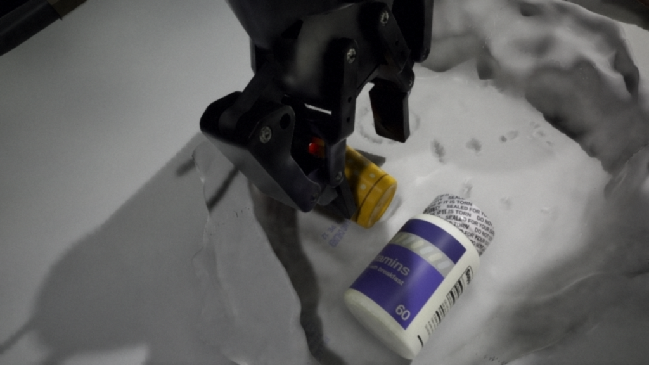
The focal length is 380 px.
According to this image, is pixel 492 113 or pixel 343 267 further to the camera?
pixel 492 113

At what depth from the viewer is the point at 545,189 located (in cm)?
25.4

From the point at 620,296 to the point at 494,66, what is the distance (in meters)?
0.204

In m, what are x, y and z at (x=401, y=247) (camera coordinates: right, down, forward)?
(0.040, 0.034, 0.198)

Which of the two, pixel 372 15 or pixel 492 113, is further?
pixel 492 113

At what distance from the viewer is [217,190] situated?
0.654 feet

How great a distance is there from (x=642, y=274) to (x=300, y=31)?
172mm

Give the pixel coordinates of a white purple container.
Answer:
(430, 288)

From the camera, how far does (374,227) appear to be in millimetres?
251

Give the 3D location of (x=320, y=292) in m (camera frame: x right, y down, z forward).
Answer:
(-0.002, 0.062, 0.214)

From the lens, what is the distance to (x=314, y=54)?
0.140 metres

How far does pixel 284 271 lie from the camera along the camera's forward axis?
6.97 inches

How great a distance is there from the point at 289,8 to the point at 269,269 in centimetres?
11.4

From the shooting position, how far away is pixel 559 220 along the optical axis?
237 mm

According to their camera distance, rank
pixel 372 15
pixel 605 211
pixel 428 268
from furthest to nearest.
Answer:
1. pixel 605 211
2. pixel 428 268
3. pixel 372 15

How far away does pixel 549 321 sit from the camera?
0.169 metres

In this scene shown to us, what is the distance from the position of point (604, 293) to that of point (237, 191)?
0.565 feet

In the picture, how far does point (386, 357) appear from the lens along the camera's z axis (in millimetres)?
203
